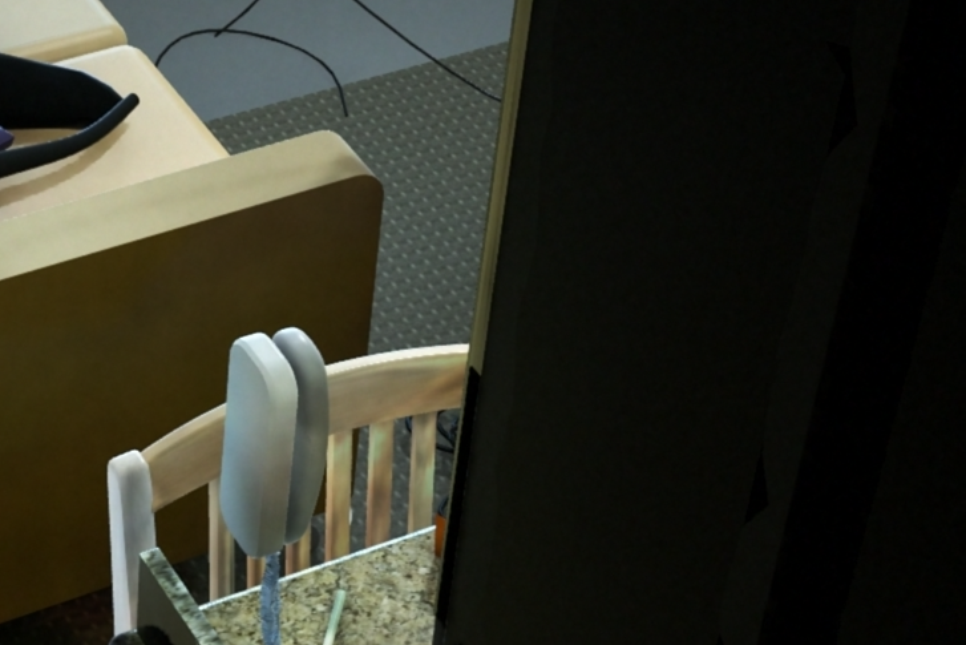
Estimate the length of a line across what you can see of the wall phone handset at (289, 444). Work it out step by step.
Real span ≈ 8.9 cm
Edge pixels: (223, 439), (328, 447)
Apparent span = √((328 - 223)² + (447 - 439)²) = 105 px
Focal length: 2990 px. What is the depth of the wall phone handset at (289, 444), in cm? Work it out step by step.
Distance from the camera = focal length × real span / apparent span = 2990 × 8.9 / 105 = 253.4 cm
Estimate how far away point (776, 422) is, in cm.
166.0
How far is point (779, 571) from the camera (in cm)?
170.7
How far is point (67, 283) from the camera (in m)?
3.60
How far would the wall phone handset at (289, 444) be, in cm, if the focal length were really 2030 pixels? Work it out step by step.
Distance from the camera = focal length × real span / apparent span = 2030 × 8.9 / 105 = 172.1 cm
